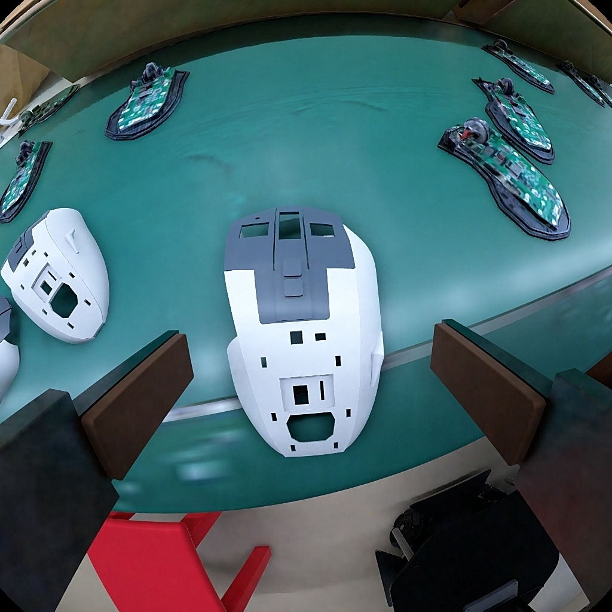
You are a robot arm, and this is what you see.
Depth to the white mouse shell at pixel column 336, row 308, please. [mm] 95
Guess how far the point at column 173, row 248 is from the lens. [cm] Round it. 14
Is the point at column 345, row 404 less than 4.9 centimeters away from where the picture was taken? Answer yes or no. no
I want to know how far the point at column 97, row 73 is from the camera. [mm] 217
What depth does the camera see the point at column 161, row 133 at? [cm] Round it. 17
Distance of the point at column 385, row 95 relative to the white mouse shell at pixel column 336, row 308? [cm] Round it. 18
